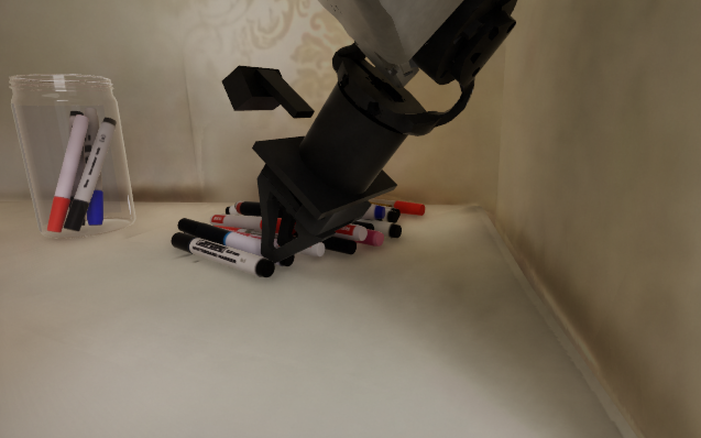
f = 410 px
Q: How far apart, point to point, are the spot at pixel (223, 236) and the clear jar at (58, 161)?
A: 0.212 meters
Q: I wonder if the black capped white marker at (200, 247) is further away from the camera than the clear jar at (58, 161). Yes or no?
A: no
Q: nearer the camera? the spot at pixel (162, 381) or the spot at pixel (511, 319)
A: the spot at pixel (162, 381)
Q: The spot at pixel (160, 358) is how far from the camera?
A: 0.215 meters
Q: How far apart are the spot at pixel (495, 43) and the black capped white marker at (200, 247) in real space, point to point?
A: 0.284 meters
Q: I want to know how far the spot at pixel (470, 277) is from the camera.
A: 0.309 meters
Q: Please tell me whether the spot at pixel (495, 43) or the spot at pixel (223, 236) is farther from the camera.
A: the spot at pixel (223, 236)
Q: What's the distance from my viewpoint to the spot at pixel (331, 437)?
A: 0.158 meters
